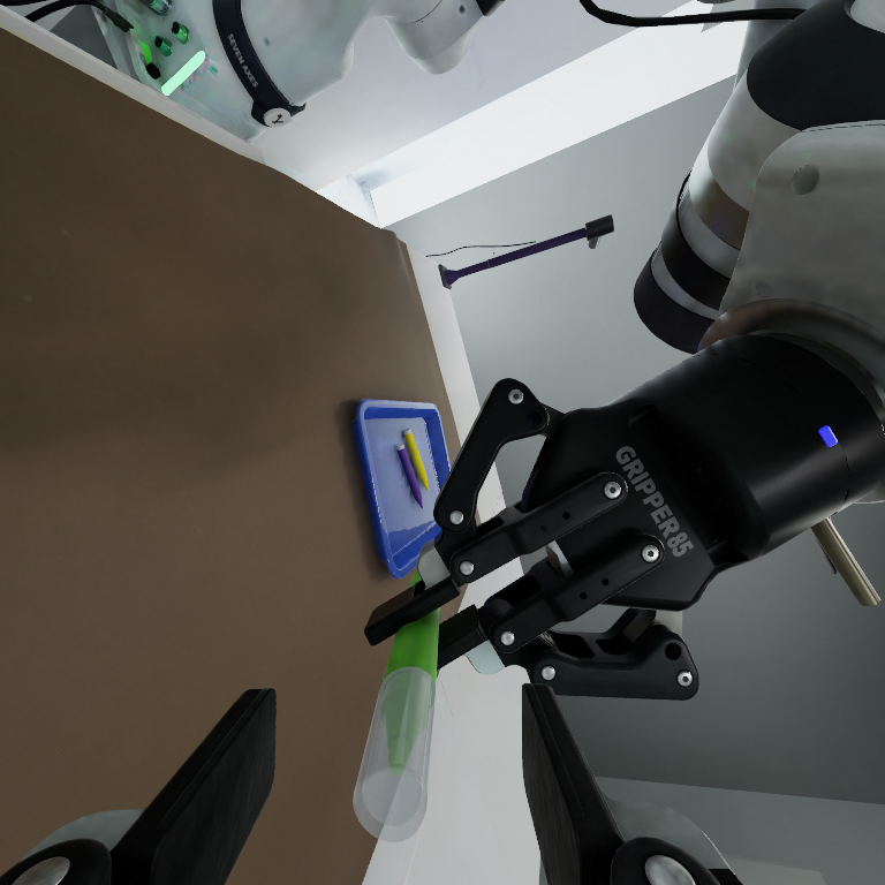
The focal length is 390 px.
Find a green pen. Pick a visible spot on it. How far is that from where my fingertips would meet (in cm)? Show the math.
Where the fingertips would meet: at (401, 717), depth ≈ 9.0 cm
Green pen: at (408, 640), depth ≈ 12.6 cm
Forward = object depth − fingertip depth = 12.6 − 9.0 = 3.6 cm
Right of the fingertips ≈ -0.2 cm
Down from the fingertips ≈ 0.0 cm
Distance = √(forward² + right² + down²) = √(3.6² + (-0.2)² + 0.0²) = 3.6 cm
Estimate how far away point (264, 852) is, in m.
0.325
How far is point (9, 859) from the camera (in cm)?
20.0
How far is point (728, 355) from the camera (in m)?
0.136
